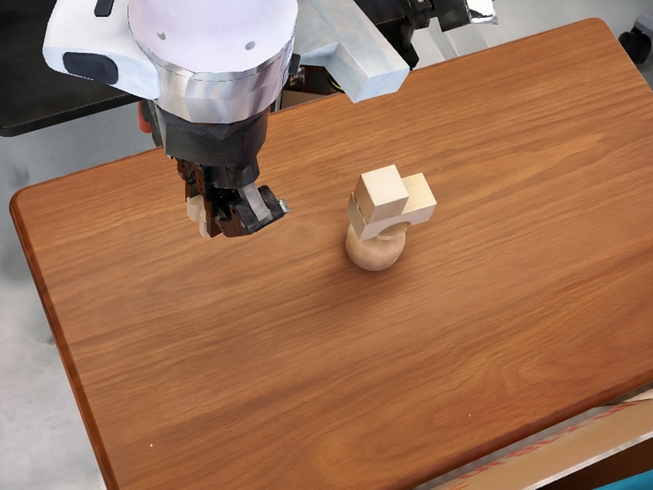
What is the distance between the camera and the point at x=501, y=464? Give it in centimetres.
72.4 centimetres
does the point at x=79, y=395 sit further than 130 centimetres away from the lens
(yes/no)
No
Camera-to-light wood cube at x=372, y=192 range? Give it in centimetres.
69.2 centimetres
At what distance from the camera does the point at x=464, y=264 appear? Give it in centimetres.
80.9 centimetres
